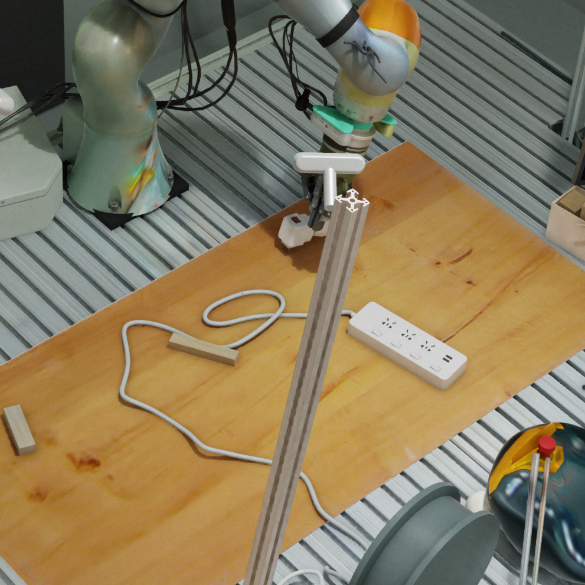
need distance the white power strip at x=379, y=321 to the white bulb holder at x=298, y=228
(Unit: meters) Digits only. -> 0.24
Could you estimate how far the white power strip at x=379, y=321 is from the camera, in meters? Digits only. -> 3.24
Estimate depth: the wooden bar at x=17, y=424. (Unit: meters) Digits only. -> 3.03
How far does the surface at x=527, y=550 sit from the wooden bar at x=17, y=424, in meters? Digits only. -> 0.86
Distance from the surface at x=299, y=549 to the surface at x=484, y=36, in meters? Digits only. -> 1.42
